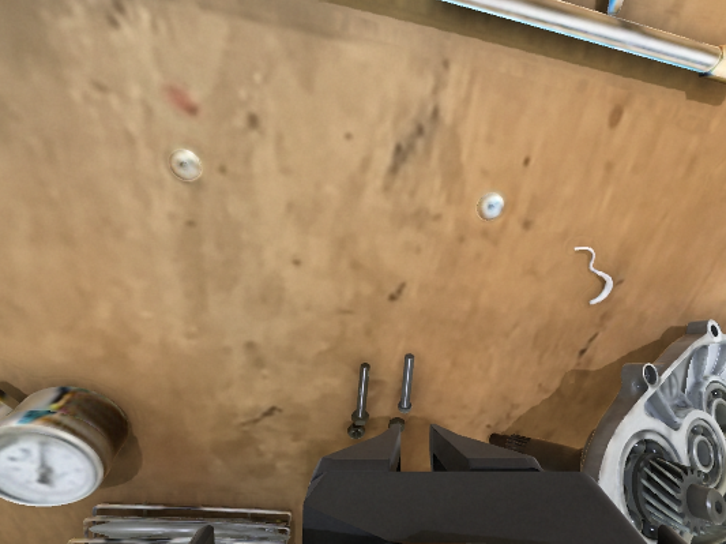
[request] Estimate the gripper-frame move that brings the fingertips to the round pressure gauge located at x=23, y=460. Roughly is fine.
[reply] left 19 cm, down 2 cm, forward 1 cm
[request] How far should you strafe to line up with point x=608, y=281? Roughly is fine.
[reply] right 11 cm
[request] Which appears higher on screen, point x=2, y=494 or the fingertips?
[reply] the fingertips
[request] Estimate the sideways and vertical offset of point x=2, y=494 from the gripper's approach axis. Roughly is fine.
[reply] left 21 cm, down 4 cm
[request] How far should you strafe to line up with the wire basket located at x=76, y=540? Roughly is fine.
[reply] left 20 cm
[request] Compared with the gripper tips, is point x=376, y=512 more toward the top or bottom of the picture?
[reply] bottom
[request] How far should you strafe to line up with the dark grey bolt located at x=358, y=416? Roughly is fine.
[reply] left 3 cm
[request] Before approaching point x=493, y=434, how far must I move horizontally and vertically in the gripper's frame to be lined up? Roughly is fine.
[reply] right 6 cm, down 4 cm
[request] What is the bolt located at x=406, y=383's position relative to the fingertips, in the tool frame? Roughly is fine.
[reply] left 0 cm, up 1 cm, forward 5 cm
